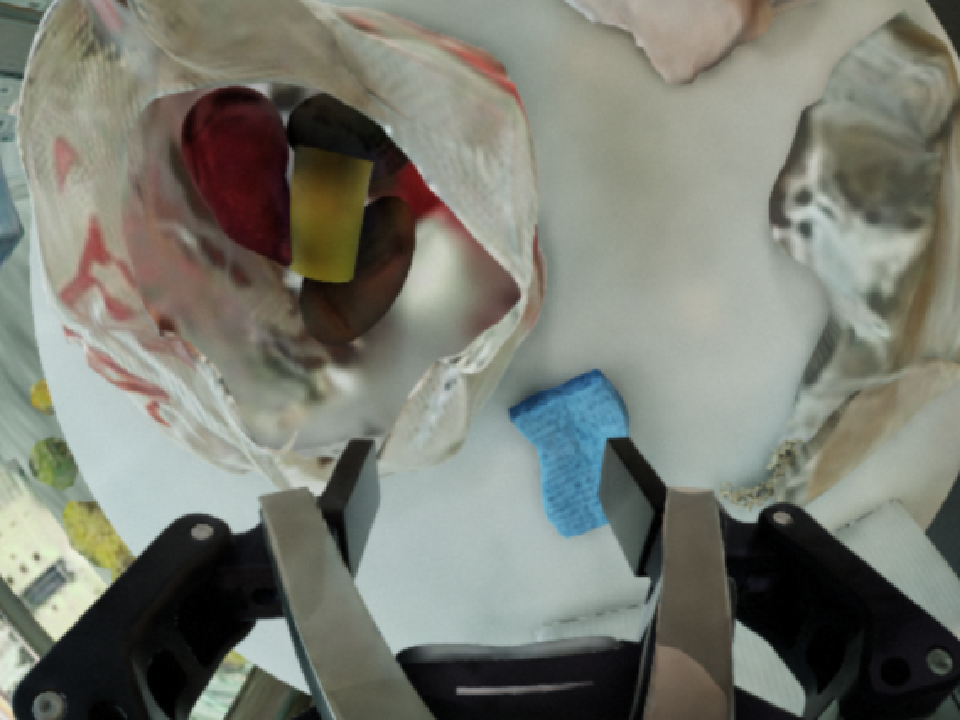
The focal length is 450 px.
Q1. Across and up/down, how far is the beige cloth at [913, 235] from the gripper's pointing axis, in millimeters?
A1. 216 millimeters to the right; 74 millimeters up

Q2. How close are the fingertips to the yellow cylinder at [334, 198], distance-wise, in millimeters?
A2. 154 millimeters

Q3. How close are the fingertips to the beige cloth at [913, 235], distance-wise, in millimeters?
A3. 230 millimeters

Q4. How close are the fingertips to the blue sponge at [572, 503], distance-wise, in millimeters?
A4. 178 millimeters

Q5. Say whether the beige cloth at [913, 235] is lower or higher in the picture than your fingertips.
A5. higher

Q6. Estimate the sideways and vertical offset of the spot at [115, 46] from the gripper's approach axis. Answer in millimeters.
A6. 172 millimeters to the left; 160 millimeters up

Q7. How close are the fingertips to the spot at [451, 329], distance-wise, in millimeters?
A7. 145 millimeters

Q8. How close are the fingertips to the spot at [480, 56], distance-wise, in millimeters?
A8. 192 millimeters

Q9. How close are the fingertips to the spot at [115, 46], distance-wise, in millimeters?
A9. 239 millimeters

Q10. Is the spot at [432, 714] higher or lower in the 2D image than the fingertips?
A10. lower

